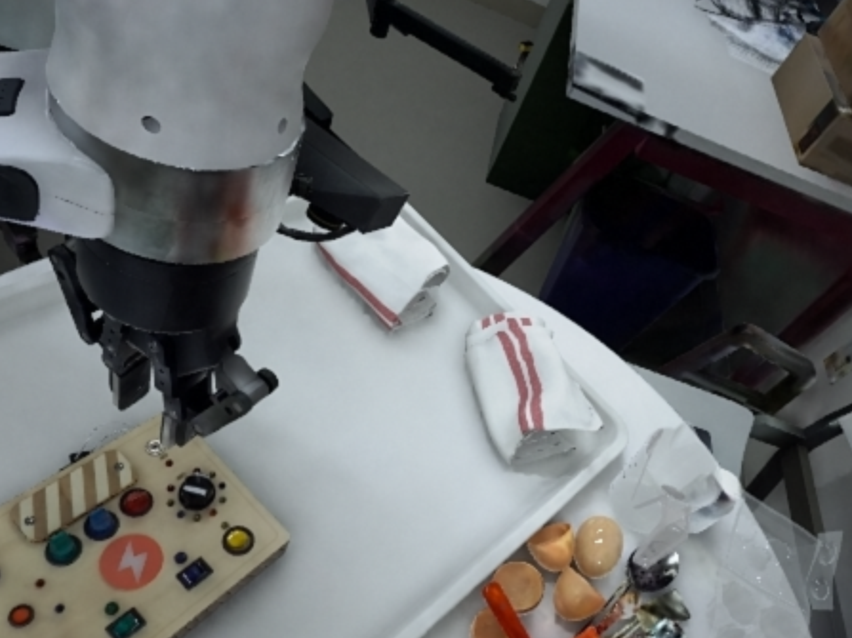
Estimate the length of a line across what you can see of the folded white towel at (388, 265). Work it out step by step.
Actual size ≈ 9.3 cm
Edge pixels: (358, 293), (421, 236)
Apparent size = sqrt((421 - 358)^2 + (293 - 236)^2) = 85 px
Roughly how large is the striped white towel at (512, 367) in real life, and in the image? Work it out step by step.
Actual size ≈ 16.2 cm
Edge pixels: (485, 318), (559, 453)
Apparent size = sqrt((559 - 485)^2 + (453 - 318)^2) = 154 px
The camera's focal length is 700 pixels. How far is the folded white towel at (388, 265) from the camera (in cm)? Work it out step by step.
Depth = focal length * actual size / apparent size = 700 * 9.3 / 85 = 76.6 cm
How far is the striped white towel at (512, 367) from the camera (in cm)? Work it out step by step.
Depth = focal length * actual size / apparent size = 700 * 16.2 / 154 = 73.6 cm
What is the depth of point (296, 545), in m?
0.573
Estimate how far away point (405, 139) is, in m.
2.213
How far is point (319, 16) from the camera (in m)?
0.218
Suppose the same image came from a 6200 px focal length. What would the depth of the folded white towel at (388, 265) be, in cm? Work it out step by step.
Depth = focal length * actual size / apparent size = 6200 * 9.3 / 85 = 678.4 cm
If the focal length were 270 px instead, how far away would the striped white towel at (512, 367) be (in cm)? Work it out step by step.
Depth = focal length * actual size / apparent size = 270 * 16.2 / 154 = 28.4 cm
